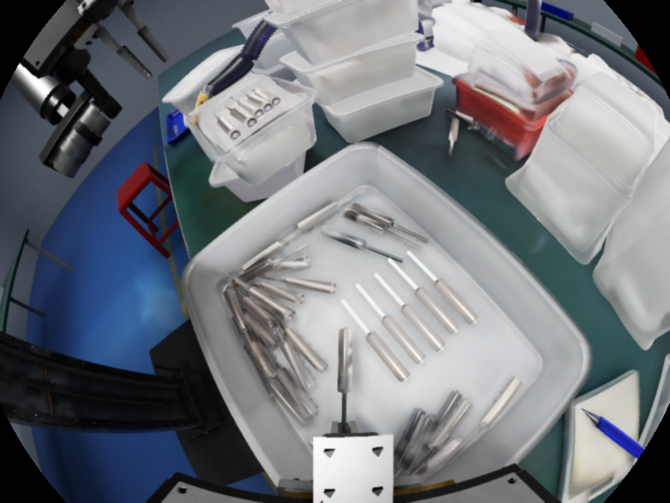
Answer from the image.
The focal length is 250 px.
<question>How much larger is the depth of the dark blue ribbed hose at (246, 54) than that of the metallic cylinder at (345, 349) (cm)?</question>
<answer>about 8.0 centimeters</answer>
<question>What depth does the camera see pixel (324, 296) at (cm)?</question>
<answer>about 23.4 centimeters</answer>
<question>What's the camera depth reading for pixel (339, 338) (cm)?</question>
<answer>about 17.9 centimeters</answer>
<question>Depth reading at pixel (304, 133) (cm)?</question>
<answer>about 22.5 centimeters</answer>
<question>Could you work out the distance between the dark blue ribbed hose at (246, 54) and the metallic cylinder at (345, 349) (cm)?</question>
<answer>about 36.7 centimeters</answer>
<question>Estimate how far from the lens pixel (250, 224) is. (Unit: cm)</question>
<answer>about 24.3 centimeters</answer>
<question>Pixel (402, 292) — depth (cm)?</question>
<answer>about 21.9 centimeters</answer>
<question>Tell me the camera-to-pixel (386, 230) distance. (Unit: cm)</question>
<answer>about 24.3 centimeters</answer>
